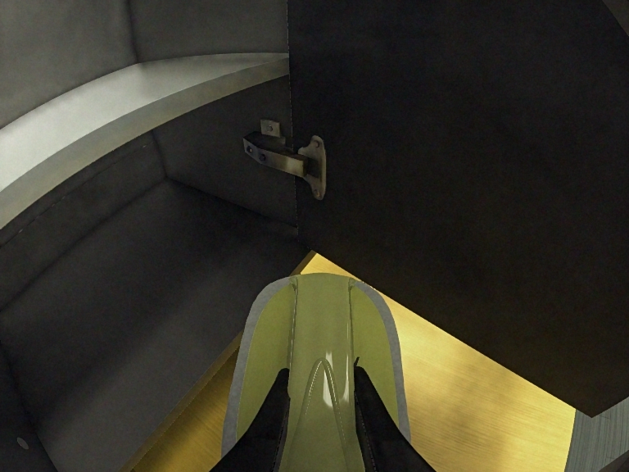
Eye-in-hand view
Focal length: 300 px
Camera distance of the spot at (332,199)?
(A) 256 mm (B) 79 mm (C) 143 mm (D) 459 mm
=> A
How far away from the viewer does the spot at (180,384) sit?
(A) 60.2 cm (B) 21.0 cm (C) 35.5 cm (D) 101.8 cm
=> B
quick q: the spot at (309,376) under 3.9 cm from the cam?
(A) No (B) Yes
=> A
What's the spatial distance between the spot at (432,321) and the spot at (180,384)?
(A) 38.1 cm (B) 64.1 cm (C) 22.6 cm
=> C
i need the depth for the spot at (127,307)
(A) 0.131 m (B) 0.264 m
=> B
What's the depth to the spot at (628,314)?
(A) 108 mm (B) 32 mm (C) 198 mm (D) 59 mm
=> A
